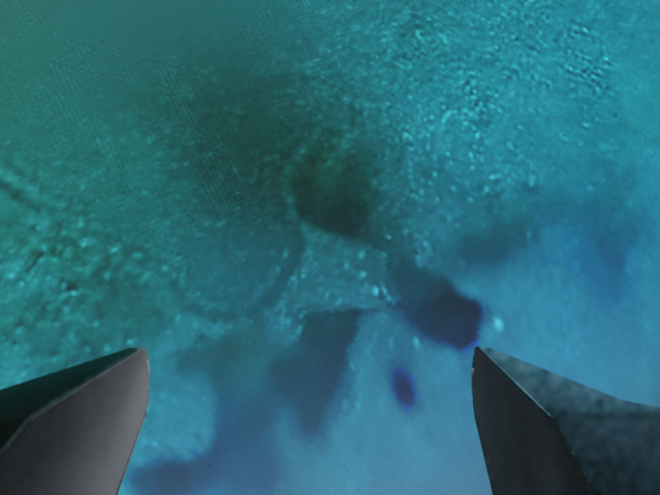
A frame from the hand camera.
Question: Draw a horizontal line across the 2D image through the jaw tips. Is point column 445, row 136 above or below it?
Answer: Above.

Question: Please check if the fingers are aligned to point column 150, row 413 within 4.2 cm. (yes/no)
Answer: No.

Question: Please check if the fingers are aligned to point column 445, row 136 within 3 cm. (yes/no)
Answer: No.

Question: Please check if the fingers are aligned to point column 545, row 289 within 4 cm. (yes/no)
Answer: No.

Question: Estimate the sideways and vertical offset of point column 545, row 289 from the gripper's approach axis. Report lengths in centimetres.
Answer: Right: 8.2 cm and down: 6.0 cm.

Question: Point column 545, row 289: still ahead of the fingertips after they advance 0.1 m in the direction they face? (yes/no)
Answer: Yes.

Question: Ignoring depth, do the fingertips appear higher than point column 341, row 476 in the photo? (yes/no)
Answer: Yes.

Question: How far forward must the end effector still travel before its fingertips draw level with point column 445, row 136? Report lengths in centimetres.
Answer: Roughly 26.7 cm.

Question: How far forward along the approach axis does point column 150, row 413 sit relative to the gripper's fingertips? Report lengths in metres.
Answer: Roughly 0.185 m.

